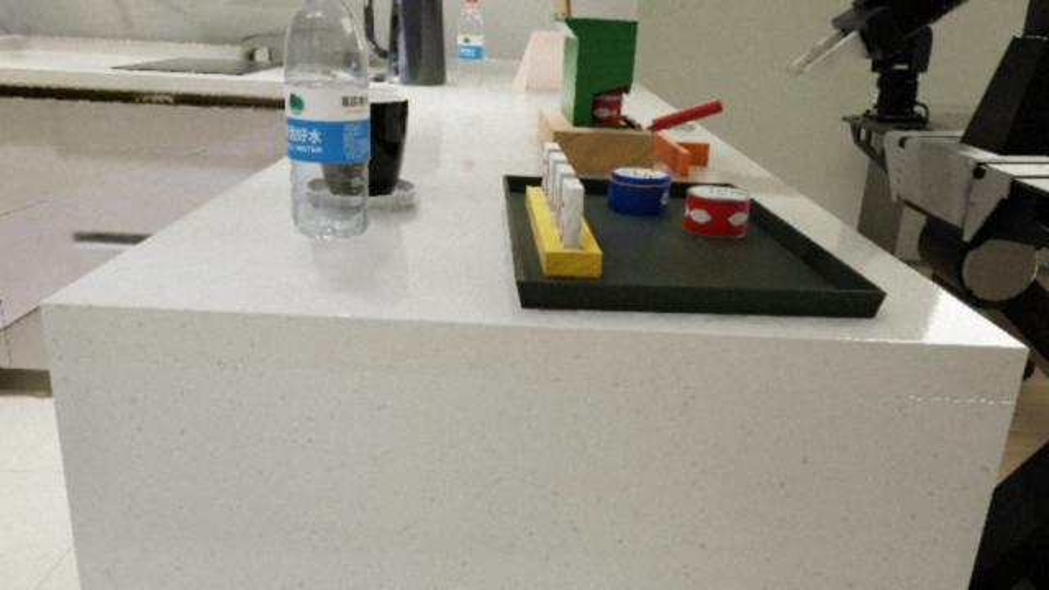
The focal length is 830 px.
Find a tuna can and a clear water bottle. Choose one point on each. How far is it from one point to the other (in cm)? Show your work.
Tuna can: pixel (722, 207), depth ≈ 70.1 cm
Clear water bottle: pixel (335, 171), depth ≈ 63.9 cm
Offset in the image plane ≈ 31.3 cm
Depth offset = 70.1 - 63.9 = 6.2 cm
Total distance = sqrt(offset in the image plane^2 + depth offset^2) = sqrt(31.3^2 + 6.2^2) = 31.9 cm
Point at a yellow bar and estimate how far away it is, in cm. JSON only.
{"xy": [546, 238], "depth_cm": 61.6}
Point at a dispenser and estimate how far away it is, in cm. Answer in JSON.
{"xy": [603, 66], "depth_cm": 99.3}
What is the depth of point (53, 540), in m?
1.631
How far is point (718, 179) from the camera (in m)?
1.006
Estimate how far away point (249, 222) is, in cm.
70.8
